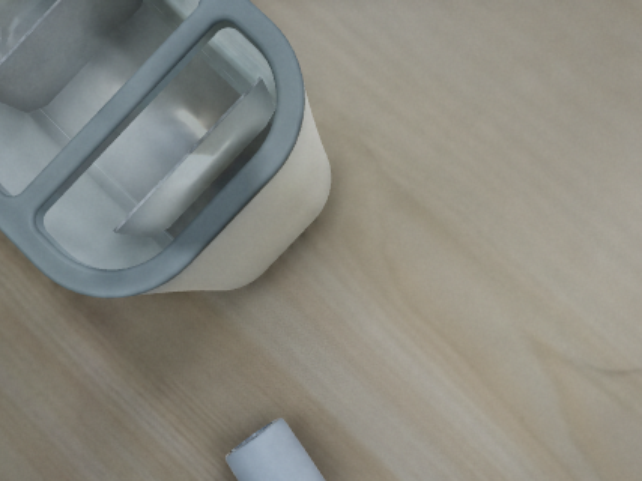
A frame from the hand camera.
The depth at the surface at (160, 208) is 25.4cm.
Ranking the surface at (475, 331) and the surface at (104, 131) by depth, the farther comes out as the surface at (475, 331).
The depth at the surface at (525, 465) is 26.2cm.
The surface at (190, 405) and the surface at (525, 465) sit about 12.3cm from each other.
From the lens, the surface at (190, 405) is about 27.5cm away.
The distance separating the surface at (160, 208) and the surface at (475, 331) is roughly 12.0cm.
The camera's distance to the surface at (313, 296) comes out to 27.4cm.
